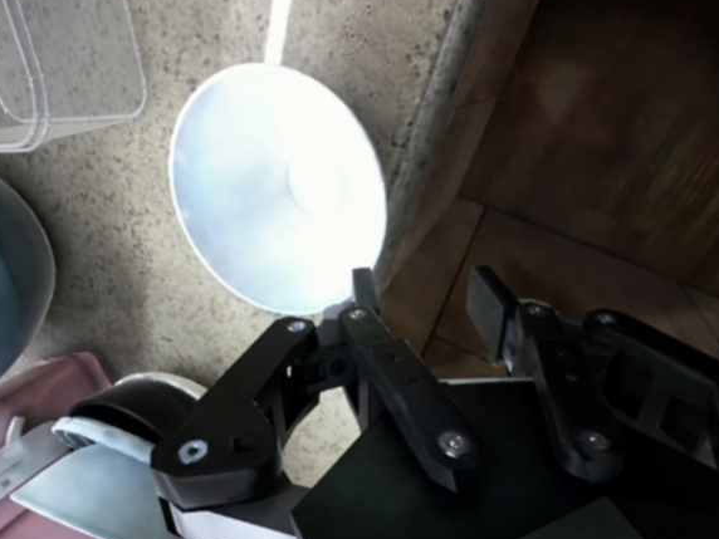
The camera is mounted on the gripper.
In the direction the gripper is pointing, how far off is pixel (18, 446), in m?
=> 0.13
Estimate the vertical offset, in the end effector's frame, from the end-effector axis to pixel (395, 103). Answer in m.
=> up 0.07
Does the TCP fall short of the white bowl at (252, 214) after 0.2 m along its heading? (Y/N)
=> N
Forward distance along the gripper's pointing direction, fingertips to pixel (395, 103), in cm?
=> 9
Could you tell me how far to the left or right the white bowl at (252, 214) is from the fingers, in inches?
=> left 3
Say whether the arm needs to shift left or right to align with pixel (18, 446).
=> left
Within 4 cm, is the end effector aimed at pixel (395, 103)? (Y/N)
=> N
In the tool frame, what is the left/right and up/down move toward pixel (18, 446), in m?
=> left 0.33, down 0.22
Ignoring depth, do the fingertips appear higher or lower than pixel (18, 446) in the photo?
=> higher
